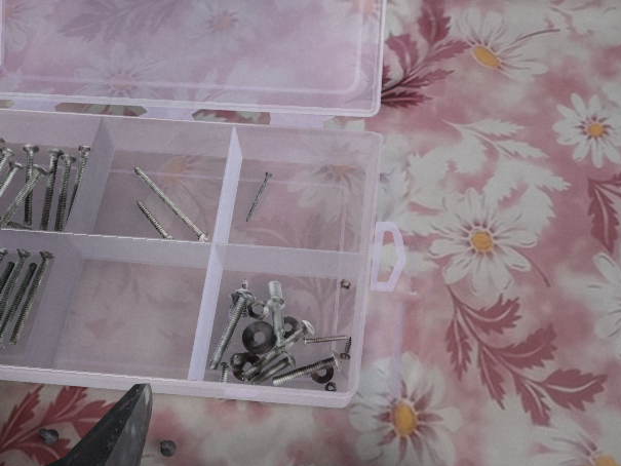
Q1. In the photo, does the bolt near [70, 158] appear to the left of the hand? (yes/no)
A1. Yes.

Q2. Point [604, 317], left of the hand or right of it?
A2. Right.

Q3. lateral delta fingertips to point [67, 439]
A3. 146 mm left.

Q4. In which lateral direction, left or right, does point [533, 34] sit relative to the gripper?
A4. Right.

Q5. What depth does the camera see the bolt near [70, 158] at?
A5. 442 mm.

Q6. I want to point straight at point [67, 439]. In my camera view, up or down?
A6. Down.

